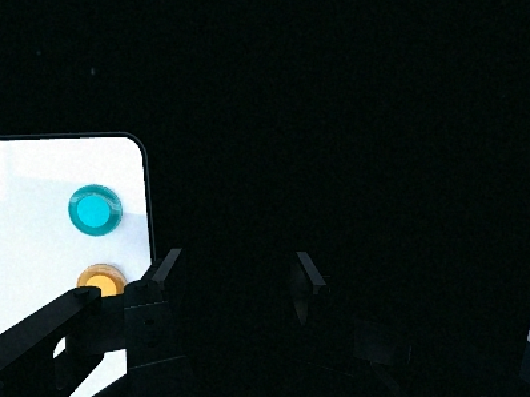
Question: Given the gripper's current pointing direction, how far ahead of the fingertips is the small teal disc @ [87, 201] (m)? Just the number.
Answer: 0.024

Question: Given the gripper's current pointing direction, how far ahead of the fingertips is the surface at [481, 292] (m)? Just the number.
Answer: 0.035

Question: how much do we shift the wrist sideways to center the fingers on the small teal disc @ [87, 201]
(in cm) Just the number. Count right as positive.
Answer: -8.4

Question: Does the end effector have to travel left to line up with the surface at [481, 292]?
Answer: No

